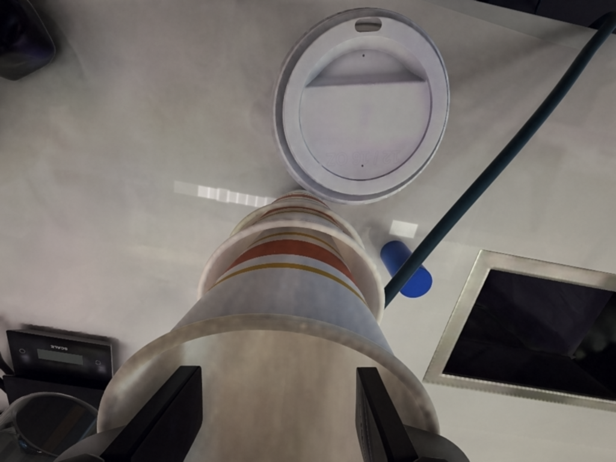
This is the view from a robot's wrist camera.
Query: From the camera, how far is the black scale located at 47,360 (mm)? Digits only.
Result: 318
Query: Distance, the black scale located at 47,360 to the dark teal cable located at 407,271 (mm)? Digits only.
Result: 416
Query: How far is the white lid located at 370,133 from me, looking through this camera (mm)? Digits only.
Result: 129
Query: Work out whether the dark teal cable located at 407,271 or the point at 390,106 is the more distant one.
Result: dark teal cable located at 407,271
